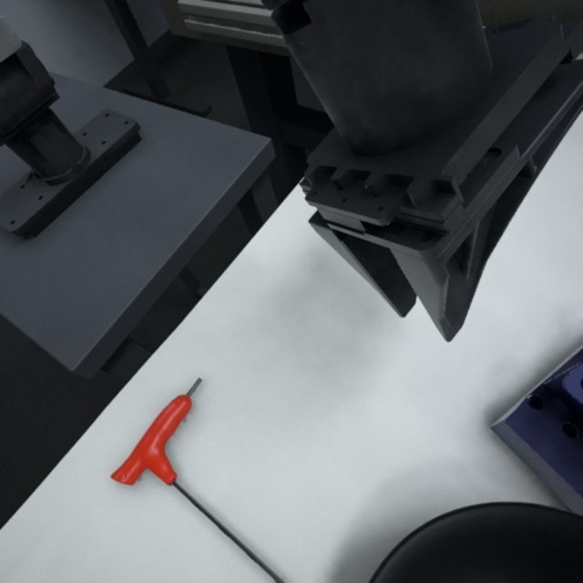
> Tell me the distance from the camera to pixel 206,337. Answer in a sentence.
The camera is 0.326 metres from pixel 206,337.
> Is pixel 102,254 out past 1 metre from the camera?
nope
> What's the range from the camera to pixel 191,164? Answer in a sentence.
The depth is 0.441 metres.
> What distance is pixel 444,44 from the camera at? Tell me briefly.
Approximately 0.107 metres.
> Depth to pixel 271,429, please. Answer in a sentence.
The depth is 0.279 metres.
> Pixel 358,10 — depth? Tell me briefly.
Depth: 0.099 metres.
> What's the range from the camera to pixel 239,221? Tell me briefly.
Depth: 1.532 metres.
